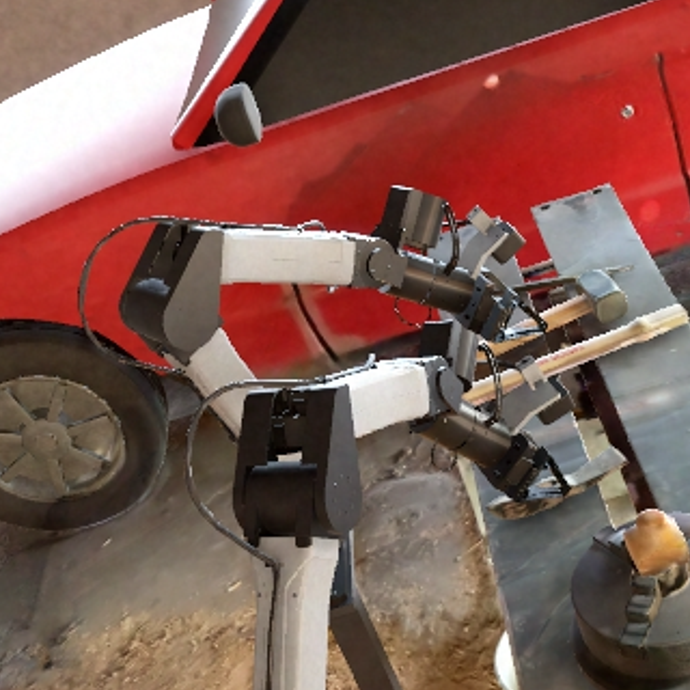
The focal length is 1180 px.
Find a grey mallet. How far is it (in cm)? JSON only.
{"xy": [602, 292], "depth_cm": 168.6}
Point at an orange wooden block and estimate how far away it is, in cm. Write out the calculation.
Pixel: (652, 548)
Edge pixels: (640, 513), (668, 569)
Apparent span = √((668 − 640)² + (569 − 513)²) = 63 px
Real span ≈ 5.8 cm
Depth = focal length × real span / apparent span = 1180 × 5.8 / 63 = 108.6 cm
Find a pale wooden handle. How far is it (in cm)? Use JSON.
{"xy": [615, 339], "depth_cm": 162.1}
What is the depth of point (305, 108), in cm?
262.4
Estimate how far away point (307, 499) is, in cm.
96.7
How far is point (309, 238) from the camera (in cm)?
128.9
